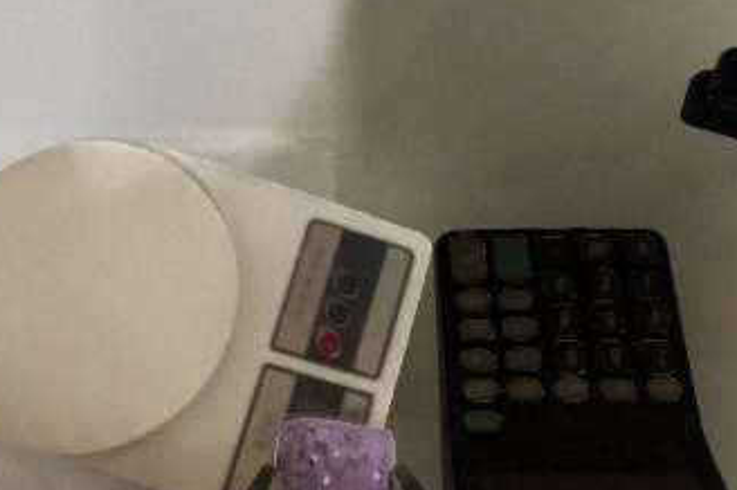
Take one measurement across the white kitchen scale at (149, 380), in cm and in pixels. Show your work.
Physical size ~ 15.1 cm
Edge pixels: (115, 474), (215, 164)
Size in the image = sqrt((215 - 115)**2 + (474 - 164)**2) = 326 px
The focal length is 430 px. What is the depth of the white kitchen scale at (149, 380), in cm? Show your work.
Distance = focal length * physical size / size in the image = 430 * 15.1 / 326 = 19.9 cm
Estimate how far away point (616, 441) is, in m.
0.197
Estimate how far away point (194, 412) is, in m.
0.197
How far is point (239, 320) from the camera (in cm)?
20.2
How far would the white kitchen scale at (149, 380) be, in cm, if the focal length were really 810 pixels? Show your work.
Distance = focal length * physical size / size in the image = 810 * 15.1 / 326 = 37.5 cm
